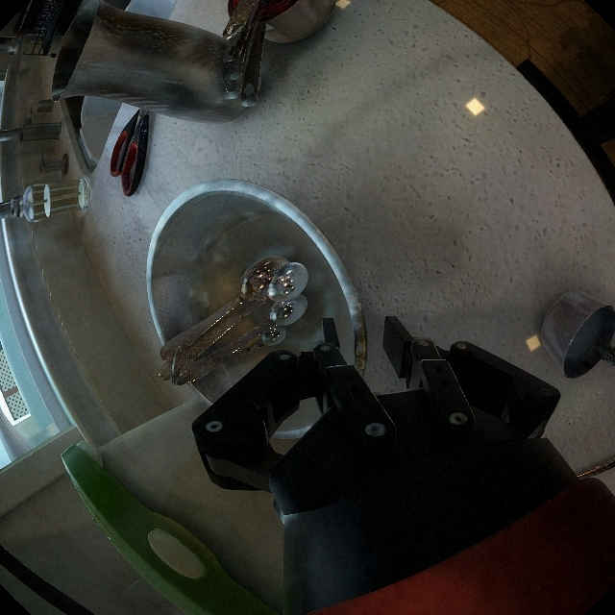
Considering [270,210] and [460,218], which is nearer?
[460,218]

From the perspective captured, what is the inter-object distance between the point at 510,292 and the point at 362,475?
0.567 feet

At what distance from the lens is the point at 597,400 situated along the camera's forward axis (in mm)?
142

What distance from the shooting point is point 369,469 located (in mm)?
64

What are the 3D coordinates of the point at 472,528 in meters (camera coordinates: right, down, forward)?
(0.023, 0.030, 0.026)

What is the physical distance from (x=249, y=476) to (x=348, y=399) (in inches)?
1.52

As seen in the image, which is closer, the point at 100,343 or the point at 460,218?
the point at 460,218

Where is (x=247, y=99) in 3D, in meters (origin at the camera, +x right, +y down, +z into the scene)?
(-0.045, -0.156, 0.171)

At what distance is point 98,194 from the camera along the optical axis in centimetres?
37.5

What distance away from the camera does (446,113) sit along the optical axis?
146 millimetres

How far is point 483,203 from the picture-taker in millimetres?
156

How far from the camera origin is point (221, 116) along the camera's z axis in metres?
0.198

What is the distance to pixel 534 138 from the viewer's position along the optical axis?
122mm

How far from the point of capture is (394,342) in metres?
0.149

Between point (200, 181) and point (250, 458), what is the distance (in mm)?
271

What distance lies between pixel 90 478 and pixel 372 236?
0.901 feet

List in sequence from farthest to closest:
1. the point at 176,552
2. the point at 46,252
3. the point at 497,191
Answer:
the point at 46,252, the point at 497,191, the point at 176,552

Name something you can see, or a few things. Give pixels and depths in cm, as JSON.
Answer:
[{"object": "clear soap dispenser", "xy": [39, 199], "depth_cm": 30.1}, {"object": "metal measuring spoons", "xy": [264, 282], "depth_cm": 22.2}, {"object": "tall metal container", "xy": [102, 62], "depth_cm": 8.9}, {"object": "scissors", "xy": [136, 143], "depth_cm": 27.2}]
